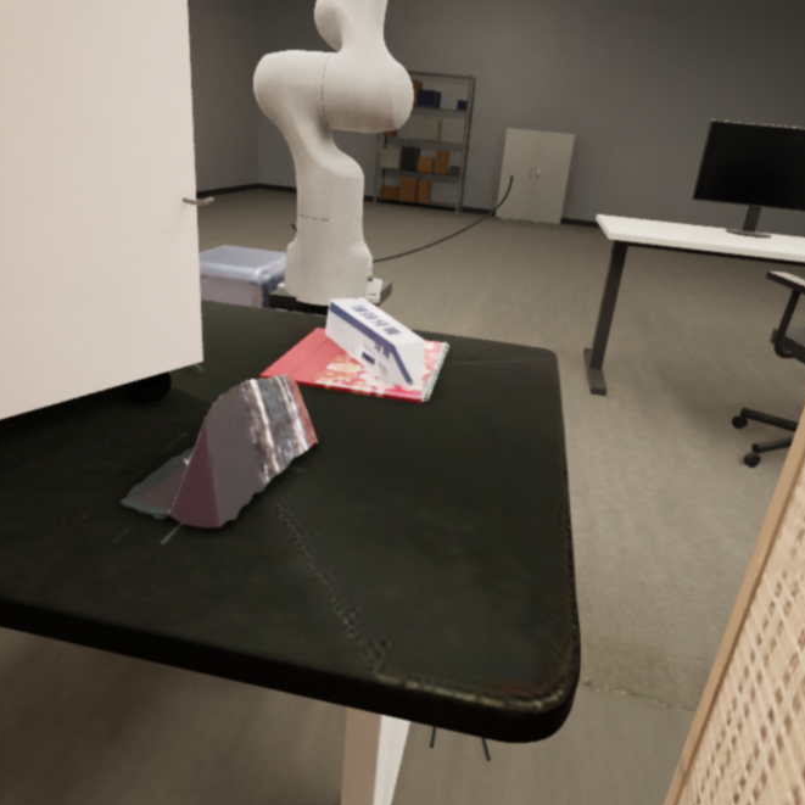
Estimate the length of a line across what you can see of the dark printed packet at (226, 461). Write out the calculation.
Actual span ~ 6.9 cm
Endpoints: (199, 432), (254, 491)
Span in the image = sqrt((254 - 199)**2 + (491 - 432)**2) = 81 px
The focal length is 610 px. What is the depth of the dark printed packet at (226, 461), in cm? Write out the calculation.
Distance from the camera = focal length * actual span / span in the image = 610 * 6.9 / 81 = 52.0 cm
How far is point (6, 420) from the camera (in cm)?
61.0
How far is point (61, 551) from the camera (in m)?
0.442
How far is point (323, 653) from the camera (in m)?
0.378
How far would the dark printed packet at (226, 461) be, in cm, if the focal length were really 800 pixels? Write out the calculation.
Distance from the camera = focal length * actual span / span in the image = 800 * 6.9 / 81 = 68.1 cm
